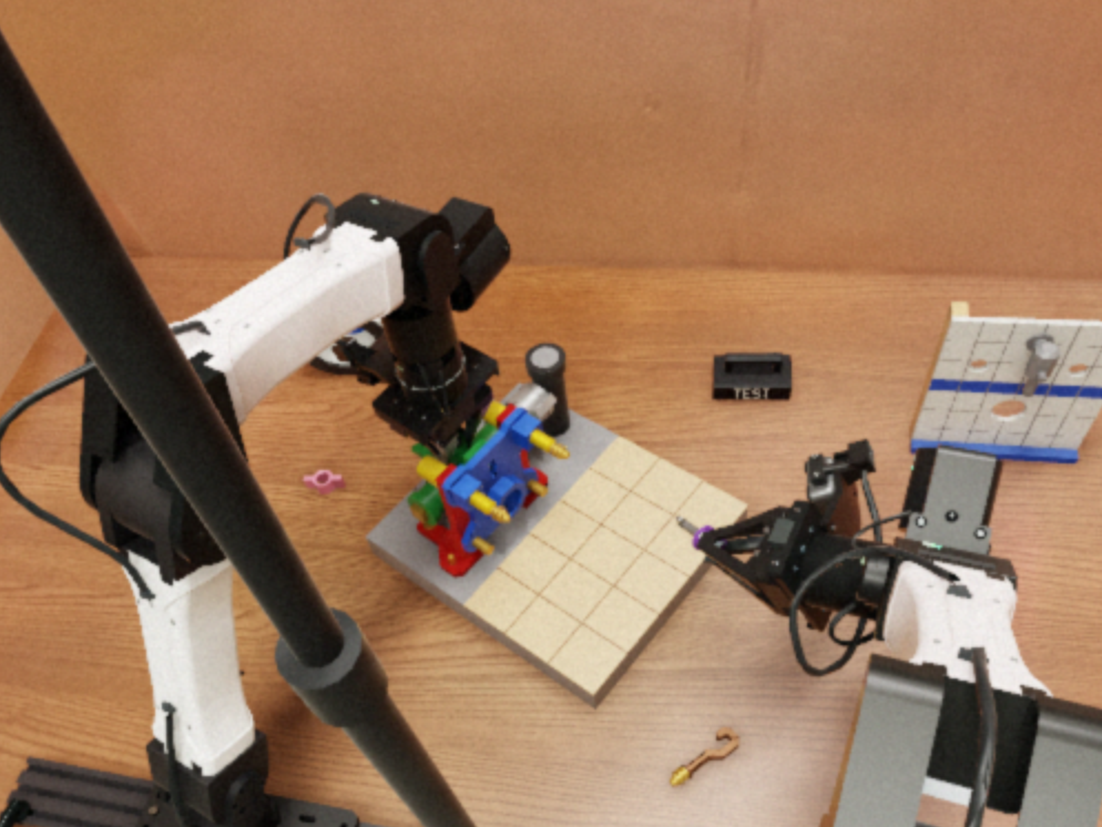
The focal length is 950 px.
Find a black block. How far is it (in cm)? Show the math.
Position in the image: (750, 384)
Edge pixels: (711, 376), (791, 376)
Span in the image = 791 − 711 = 80 px
Actual span ≈ 8.5 cm
Depth = focal length × actual span / span in the image = 950 × 8.5 / 80 = 100.9 cm
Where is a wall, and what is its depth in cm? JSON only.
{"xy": [1034, 355], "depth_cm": 83.1}
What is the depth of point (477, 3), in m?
0.95
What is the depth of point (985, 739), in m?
0.36
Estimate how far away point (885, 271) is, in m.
1.13
